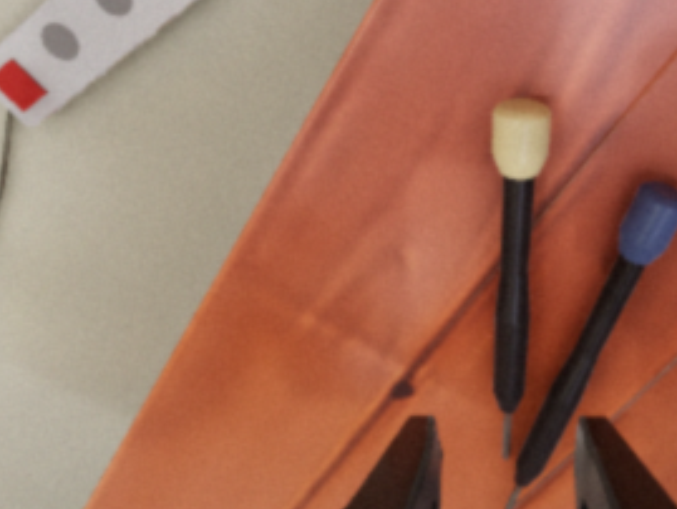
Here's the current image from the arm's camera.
[INFO] the small black handled screwdriver located at (663, 215) distance from viewpoint (centimeters): 15.8
[INFO] camera-nearest of the spot at pixel (650, 197) and the spot at pixel (401, 447): spot at pixel (401, 447)
[INFO] distance camera to the spot at pixel (162, 6) (centimeters): 61.0
[INFO] direct distance the small black handled screwdriver located at (663, 215)–the spot at pixel (391, 477) (centimeters): 9.7
[INFO] measured distance the spot at pixel (358, 505) to the spot at pixel (650, 197) (centimeters): 10.5
[INFO] straight-line distance the spot at pixel (580, 371) to the spot at pixel (162, 6) (centimeters): 50.8
